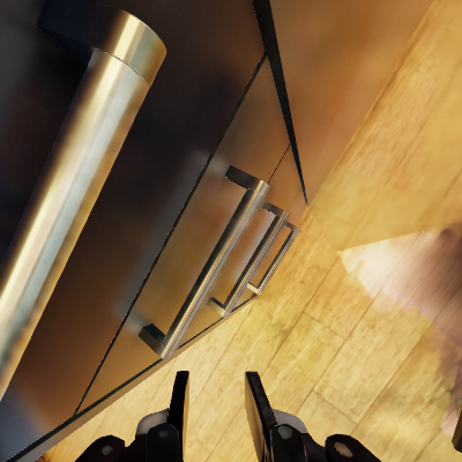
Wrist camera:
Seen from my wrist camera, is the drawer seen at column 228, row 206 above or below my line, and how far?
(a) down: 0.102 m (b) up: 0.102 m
b
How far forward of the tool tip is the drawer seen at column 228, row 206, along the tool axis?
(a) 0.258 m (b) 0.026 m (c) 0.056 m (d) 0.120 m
d
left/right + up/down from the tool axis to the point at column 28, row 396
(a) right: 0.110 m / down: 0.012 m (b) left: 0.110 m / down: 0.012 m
b
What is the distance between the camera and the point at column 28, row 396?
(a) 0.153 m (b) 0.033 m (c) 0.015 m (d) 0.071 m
a
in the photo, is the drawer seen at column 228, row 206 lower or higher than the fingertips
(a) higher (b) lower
a
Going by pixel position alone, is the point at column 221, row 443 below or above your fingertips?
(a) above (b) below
b
